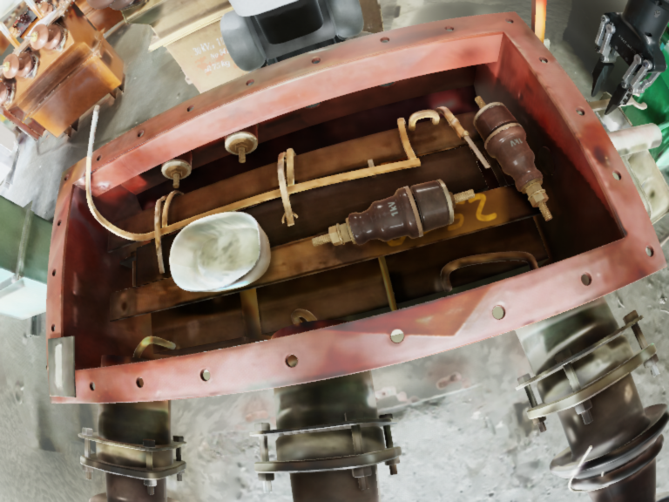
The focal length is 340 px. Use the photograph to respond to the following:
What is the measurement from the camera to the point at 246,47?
0.558 metres

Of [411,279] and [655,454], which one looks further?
[411,279]

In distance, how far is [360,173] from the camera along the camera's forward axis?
36.7cm

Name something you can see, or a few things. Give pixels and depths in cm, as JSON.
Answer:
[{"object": "grey metal plate", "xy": [56, 349], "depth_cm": 31.4}, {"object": "brown cylinder", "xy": [492, 111], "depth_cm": 33.7}, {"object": "brown ceramic insulator", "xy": [510, 151], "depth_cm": 32.7}, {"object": "white tub", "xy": [216, 254], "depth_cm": 39.8}, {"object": "small insulator", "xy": [393, 221], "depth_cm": 32.3}, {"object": "orange transformer tank", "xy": [70, 39], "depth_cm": 108.3}]

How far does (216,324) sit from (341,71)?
37.3 cm

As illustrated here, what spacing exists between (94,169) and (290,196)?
11.41 inches

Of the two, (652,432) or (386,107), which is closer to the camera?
(652,432)

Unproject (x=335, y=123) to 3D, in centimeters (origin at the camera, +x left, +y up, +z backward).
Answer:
(-0.2, 19.7, -50.1)

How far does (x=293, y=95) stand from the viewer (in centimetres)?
37.1

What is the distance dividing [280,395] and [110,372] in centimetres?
18.9

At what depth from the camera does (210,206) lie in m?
0.428

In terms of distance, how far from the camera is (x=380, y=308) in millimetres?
415

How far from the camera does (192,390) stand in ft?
0.874

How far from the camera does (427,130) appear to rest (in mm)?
398

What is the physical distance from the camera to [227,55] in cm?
110.0

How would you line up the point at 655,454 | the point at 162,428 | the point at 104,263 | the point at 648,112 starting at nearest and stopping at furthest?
the point at 655,454 < the point at 162,428 < the point at 104,263 < the point at 648,112

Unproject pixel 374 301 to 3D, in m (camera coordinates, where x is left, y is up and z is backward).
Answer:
(-0.049, -0.063, -0.418)

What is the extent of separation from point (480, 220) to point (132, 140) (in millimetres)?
442
